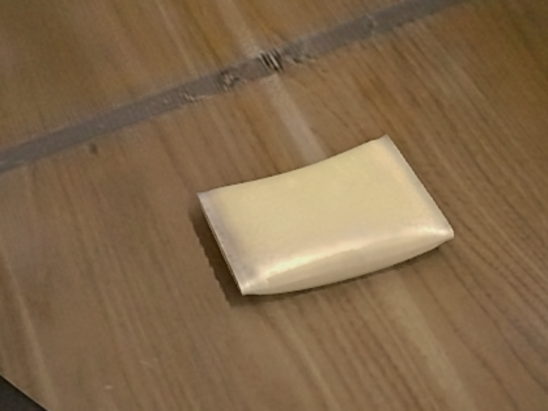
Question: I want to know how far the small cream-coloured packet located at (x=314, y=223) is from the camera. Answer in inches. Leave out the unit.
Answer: 29.8

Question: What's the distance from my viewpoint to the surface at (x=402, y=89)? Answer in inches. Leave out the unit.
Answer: 33.6

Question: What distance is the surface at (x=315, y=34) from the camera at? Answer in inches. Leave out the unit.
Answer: 35.3

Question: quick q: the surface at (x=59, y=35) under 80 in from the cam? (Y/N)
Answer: Y

